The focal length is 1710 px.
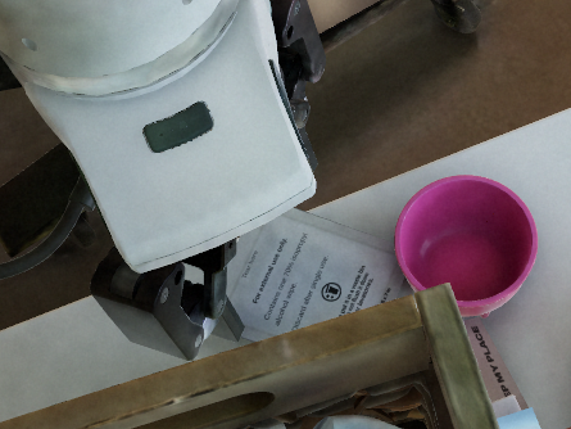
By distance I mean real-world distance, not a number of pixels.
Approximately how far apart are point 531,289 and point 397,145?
1.211 metres

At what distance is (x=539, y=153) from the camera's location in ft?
2.494

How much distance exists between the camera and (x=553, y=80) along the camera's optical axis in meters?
1.960

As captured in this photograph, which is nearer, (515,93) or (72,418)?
(72,418)

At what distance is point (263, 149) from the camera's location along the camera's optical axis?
51.1cm

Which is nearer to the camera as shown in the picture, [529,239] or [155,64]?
[155,64]

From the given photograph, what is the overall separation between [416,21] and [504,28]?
10.4 cm

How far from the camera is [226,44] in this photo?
51.8cm

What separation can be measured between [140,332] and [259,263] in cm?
11.9

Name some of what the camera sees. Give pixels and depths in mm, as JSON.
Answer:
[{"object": "pink cup", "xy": [471, 244], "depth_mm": 742}]

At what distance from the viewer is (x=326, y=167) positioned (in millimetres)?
1937

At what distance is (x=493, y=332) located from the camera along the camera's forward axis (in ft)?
2.393

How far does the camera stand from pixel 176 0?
1.626 feet

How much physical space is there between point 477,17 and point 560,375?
4.179 ft

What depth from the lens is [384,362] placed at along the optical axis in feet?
1.631

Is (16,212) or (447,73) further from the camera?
(447,73)

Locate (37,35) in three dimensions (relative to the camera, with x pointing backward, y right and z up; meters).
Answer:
(-0.496, -0.072, 0.052)

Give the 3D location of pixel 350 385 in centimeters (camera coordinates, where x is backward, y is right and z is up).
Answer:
(-50.9, 1.9, -5.1)
